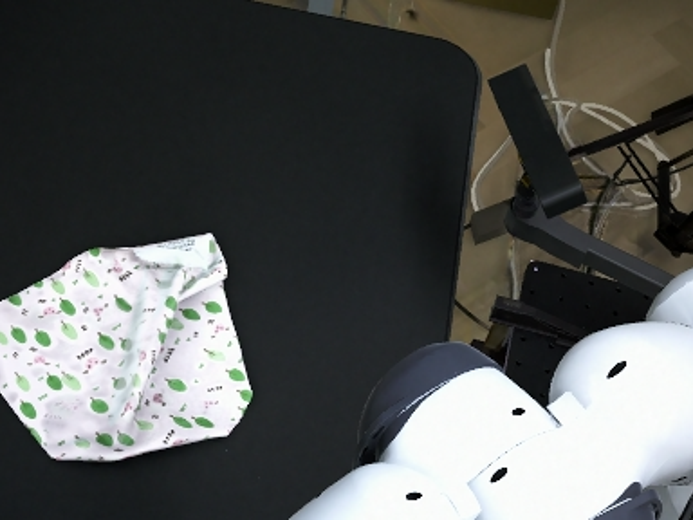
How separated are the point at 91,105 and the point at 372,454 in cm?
89.5

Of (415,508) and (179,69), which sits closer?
(415,508)

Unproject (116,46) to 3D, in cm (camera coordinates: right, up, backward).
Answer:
(-25.6, 23.8, -196.1)

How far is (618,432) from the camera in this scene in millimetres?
1098

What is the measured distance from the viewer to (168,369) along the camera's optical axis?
174.7 cm

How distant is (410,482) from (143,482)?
0.686 meters

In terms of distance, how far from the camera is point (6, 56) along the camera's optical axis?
1.931m

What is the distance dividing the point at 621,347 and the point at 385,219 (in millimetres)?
793

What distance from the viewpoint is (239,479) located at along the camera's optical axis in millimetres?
1694

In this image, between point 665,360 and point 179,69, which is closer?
point 665,360

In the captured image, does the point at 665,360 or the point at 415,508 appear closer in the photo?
the point at 415,508

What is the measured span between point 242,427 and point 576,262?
364 mm

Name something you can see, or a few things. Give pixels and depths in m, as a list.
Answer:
- white towel [76,336]: 1.752 m

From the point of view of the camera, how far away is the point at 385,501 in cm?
101.9

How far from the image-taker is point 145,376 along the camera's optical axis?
1.713 metres

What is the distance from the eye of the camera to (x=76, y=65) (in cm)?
193.8

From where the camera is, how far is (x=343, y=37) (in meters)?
2.015

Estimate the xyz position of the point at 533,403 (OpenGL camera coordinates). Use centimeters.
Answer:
(11.9, -9.1, -111.6)
